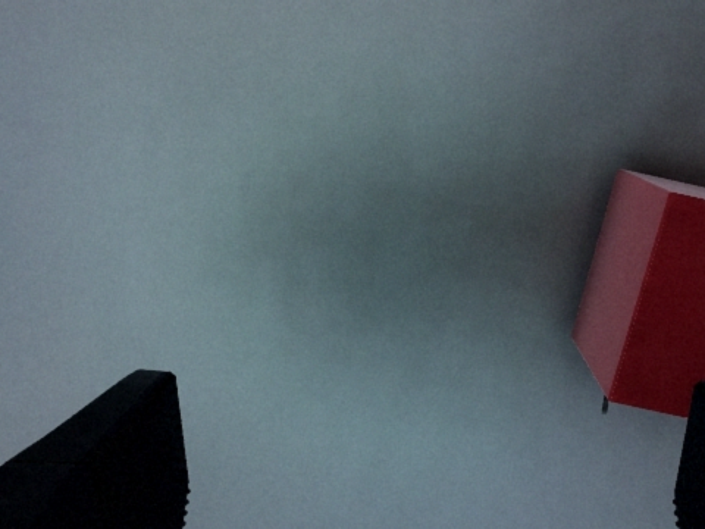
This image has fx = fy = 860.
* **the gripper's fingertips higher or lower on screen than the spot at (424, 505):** higher
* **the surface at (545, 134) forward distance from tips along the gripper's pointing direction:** 8.0 centimetres
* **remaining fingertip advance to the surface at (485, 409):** 6.6 centimetres
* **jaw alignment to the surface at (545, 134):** right: 2.5 centimetres, up: 1.9 centimetres
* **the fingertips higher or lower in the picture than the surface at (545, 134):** lower
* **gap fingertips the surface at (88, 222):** 10.8 centimetres
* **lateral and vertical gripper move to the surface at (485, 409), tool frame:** right: 1.4 centimetres, down: 4.4 centimetres
